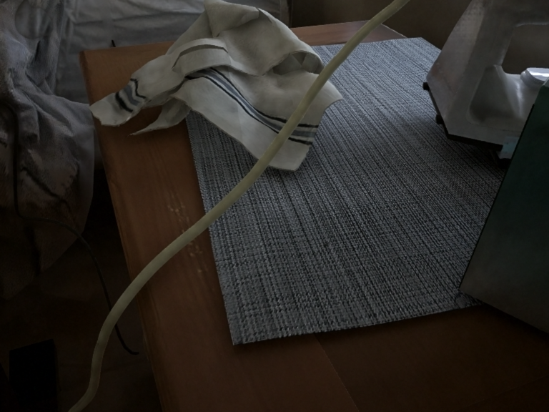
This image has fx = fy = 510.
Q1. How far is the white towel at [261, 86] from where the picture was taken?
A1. 0.452 m

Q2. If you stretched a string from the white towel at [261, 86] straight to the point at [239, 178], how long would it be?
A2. 0.107 m

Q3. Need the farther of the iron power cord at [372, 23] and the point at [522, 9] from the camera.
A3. The point at [522, 9]

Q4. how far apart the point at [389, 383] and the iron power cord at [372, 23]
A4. 0.208 m

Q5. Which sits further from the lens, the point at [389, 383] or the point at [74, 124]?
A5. The point at [74, 124]

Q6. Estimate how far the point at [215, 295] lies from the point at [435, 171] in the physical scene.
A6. 0.216 m

